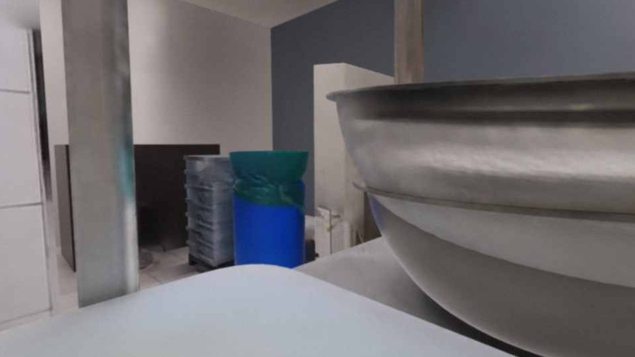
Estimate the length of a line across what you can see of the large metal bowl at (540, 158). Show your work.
Physical size ≈ 3.5 cm
Endpoints: (540, 75), (540, 207)
Apparent size = 207 − 75 = 132 px
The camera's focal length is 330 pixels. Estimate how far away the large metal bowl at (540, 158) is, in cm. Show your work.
Depth = focal length × physical size ÷ apparent size = 330 × 3.5 ÷ 132 = 8.8 cm
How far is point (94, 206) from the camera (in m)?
0.123
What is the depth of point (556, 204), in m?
0.086
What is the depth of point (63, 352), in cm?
9.2
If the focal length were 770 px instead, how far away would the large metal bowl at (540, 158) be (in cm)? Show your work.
Depth = focal length × physical size ÷ apparent size = 770 × 3.5 ÷ 132 = 20.4 cm
